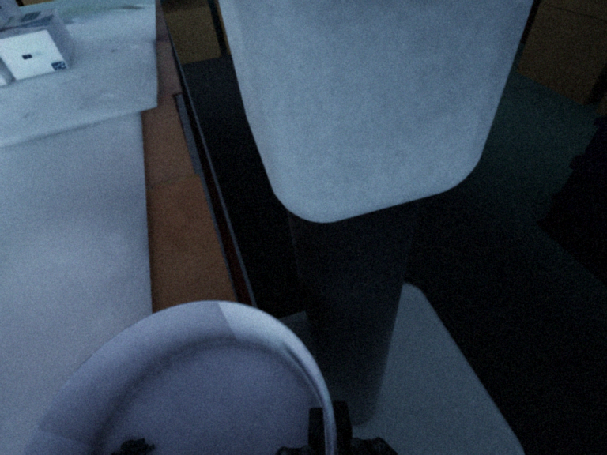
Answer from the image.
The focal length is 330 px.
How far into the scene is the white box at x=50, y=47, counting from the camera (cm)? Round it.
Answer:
Close to 85 centimeters.
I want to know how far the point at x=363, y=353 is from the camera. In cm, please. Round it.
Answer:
The depth is 44 centimeters.
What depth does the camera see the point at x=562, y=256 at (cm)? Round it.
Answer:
It's roughly 126 centimeters from the lens.
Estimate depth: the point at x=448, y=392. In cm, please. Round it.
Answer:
Looks like 73 centimeters.
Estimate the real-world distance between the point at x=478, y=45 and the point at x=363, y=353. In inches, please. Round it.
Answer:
Roughly 15 inches.
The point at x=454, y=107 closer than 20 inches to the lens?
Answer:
Yes.
